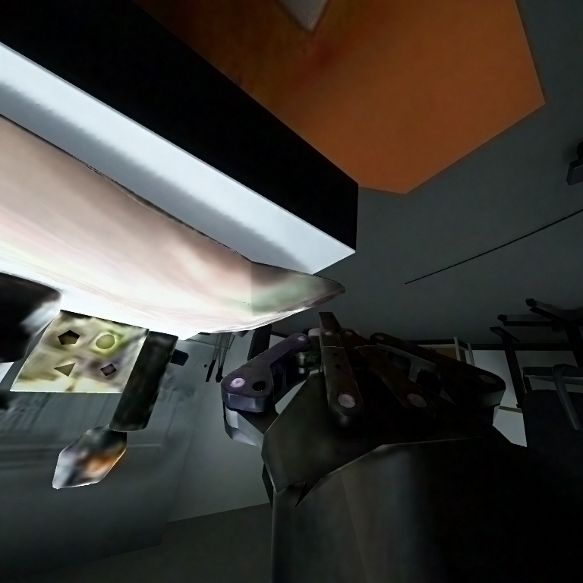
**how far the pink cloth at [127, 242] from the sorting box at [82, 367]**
49.8 centimeters

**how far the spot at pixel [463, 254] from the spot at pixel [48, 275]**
139.0 centimeters

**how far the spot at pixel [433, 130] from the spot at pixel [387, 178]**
16.3 centimeters

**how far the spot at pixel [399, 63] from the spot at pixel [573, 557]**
72.3 centimeters

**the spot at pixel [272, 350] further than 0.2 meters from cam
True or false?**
false

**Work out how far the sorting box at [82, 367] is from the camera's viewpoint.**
36.9 centimeters

